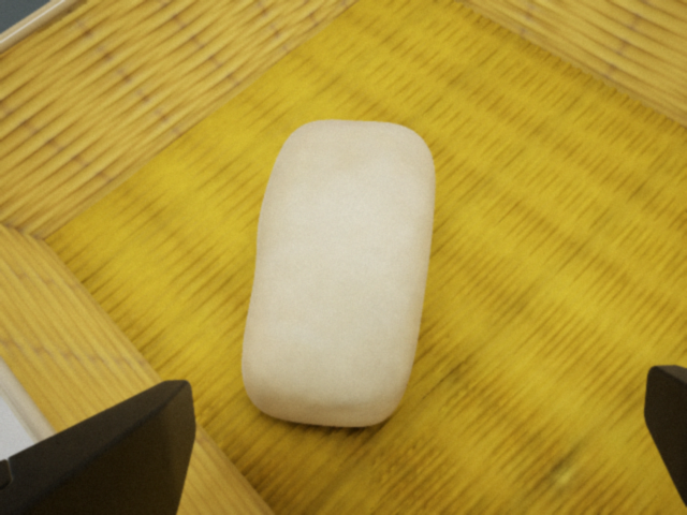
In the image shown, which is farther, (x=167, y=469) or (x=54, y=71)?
(x=54, y=71)

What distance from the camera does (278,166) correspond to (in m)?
0.233

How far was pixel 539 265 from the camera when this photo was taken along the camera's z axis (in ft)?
0.788

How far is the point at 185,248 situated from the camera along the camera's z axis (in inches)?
10.39

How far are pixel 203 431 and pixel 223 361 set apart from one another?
26 millimetres

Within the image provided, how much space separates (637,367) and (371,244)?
0.325 ft

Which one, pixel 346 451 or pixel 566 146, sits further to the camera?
pixel 566 146

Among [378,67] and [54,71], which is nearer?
[54,71]

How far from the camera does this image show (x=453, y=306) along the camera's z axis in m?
0.237

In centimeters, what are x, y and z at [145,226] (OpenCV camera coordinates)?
(-8.4, -1.3, 27.3)

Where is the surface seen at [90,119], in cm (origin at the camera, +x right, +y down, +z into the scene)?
(-10.8, -5.9, 27.6)

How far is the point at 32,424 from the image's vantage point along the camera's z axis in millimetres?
167

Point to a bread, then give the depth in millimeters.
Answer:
[319,238], 210 millimeters

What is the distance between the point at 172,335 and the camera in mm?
246

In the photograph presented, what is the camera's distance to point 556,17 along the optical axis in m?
0.284

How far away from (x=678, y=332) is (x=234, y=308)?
15.9 cm

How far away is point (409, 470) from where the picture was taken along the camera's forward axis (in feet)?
0.691

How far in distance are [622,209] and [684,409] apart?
168 mm
